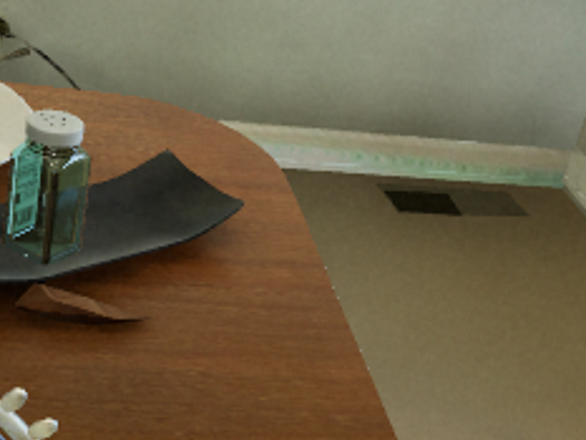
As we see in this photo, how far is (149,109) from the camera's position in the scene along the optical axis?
143.8 cm

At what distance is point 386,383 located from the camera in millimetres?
2614

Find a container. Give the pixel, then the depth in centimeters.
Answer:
[31,202], 112.7 centimeters

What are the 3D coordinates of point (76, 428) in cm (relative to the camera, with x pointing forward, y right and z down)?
(99.9, -13.6, 13.3)

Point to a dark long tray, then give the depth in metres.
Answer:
(142, 199), 1.258 metres

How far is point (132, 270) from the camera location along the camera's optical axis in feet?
3.880

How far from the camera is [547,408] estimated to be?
104.30 inches

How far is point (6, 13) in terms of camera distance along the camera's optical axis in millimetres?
2941

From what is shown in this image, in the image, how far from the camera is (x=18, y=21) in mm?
2955

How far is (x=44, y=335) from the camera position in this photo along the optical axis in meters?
1.084

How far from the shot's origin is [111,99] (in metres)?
1.440
